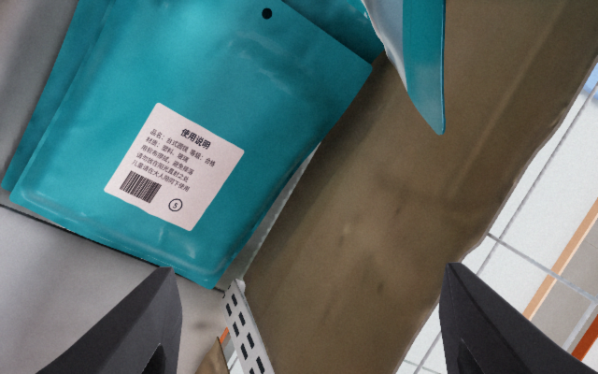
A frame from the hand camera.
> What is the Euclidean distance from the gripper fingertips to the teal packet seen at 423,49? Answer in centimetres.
I'd put it at 6.2 cm.
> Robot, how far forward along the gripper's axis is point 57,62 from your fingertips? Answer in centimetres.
Roughly 30.5 cm ahead of the tips.
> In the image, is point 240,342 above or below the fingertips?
In the image, point 240,342 is below the fingertips.
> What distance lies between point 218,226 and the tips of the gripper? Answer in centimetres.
About 32.9 cm from point 218,226.
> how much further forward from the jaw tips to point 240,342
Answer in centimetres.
21.2 cm or so.
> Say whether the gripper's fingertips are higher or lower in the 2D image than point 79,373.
The gripper's fingertips are higher in the 2D image.
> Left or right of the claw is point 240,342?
Left.
